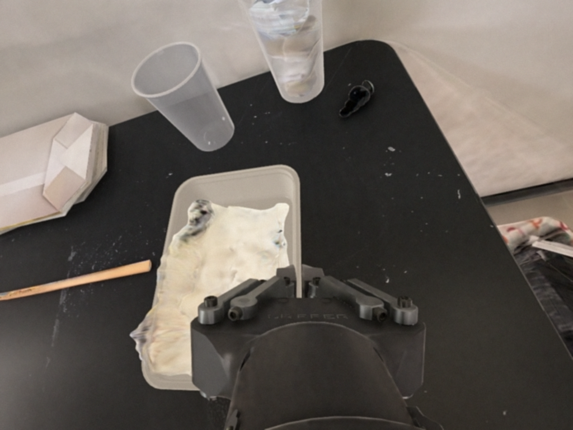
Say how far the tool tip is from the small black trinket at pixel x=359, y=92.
about 9.6 in

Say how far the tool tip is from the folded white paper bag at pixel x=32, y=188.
about 16.6 in

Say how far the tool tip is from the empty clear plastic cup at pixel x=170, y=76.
about 11.4 in

